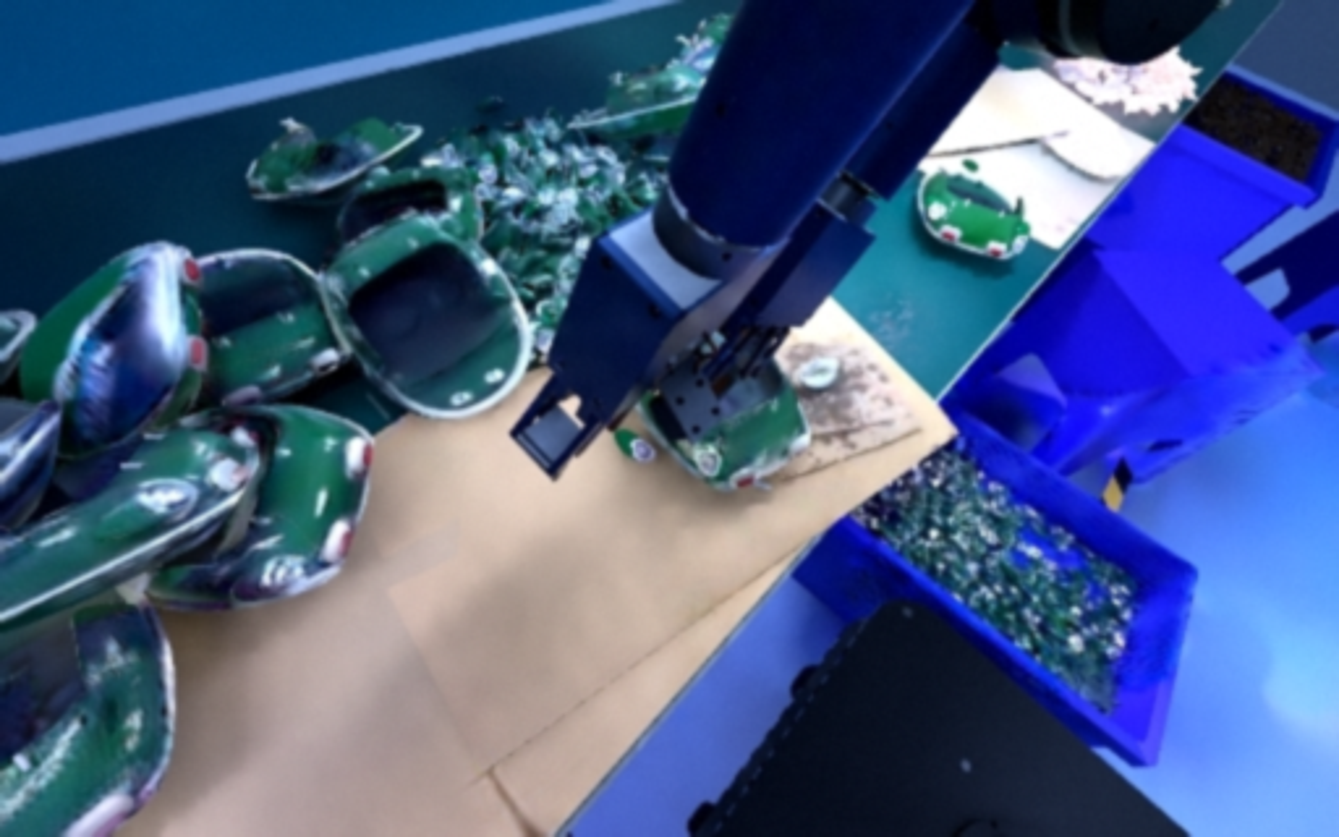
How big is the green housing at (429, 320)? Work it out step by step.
Real size ≈ 17.8 cm
Opposite edges: (373, 227), (483, 410)
Size in the image = √((483 − 373)² + (410 − 227)²) = 214 px
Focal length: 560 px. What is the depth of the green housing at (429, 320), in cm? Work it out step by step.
Depth = focal length × real size ÷ size in the image = 560 × 17.8 ÷ 214 = 46.6 cm
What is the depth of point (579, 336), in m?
0.22
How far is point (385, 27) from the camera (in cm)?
83.2
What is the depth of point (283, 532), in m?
0.35
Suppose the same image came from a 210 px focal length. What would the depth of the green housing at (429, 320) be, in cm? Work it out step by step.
Depth = focal length × real size ÷ size in the image = 210 × 17.8 ÷ 214 = 17.5 cm
